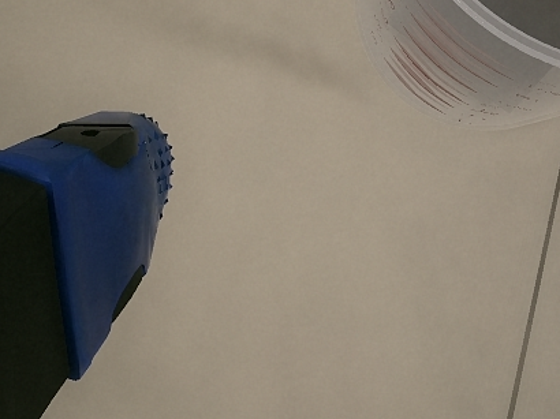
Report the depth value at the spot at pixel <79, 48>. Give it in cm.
23.8 centimeters
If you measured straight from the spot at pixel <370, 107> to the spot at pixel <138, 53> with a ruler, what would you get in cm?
6.7 centimeters
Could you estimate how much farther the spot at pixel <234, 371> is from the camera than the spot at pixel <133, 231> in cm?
12.7 centimeters
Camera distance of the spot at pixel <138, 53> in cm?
24.0 centimeters
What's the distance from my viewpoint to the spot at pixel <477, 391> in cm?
24.0 centimeters
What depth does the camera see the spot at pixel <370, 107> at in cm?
24.6 centimeters
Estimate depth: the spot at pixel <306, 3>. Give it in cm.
24.7 centimeters
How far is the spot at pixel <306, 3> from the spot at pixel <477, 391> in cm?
11.9 centimeters
